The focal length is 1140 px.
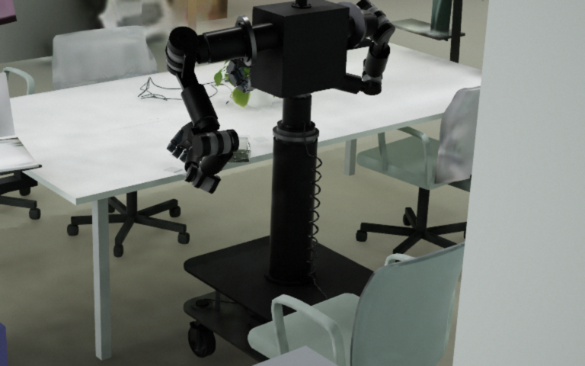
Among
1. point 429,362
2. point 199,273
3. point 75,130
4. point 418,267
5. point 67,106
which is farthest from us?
point 67,106

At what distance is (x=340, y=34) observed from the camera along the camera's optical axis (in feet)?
12.753

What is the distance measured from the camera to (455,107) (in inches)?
192.61

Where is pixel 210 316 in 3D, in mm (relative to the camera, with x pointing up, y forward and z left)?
(-497, 4256, 306)

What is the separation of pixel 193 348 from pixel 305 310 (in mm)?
1166

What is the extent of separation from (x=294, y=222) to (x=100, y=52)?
1.858 meters

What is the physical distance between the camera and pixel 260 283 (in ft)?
13.574

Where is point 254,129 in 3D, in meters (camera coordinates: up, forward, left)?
(0.223, 4.723, 0.159)

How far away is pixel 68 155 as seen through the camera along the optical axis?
433.3 centimetres

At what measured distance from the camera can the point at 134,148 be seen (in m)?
4.444

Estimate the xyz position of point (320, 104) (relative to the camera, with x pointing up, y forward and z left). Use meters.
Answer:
(0.353, 5.095, -0.124)

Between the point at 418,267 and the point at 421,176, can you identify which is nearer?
the point at 418,267

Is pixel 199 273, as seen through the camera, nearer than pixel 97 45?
Yes

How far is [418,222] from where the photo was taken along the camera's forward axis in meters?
5.413

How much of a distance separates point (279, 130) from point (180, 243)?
1.591 m

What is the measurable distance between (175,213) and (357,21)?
2015mm

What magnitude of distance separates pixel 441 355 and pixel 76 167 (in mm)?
1541

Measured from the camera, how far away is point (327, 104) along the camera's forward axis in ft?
16.729

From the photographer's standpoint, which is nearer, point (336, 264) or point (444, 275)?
point (444, 275)

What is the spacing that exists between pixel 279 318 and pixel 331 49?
3.178ft

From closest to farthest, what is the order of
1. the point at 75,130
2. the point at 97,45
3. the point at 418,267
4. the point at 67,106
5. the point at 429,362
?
the point at 418,267 < the point at 429,362 < the point at 75,130 < the point at 67,106 < the point at 97,45

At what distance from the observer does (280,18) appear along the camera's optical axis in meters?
3.722

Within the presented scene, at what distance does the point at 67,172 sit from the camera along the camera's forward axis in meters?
4.165
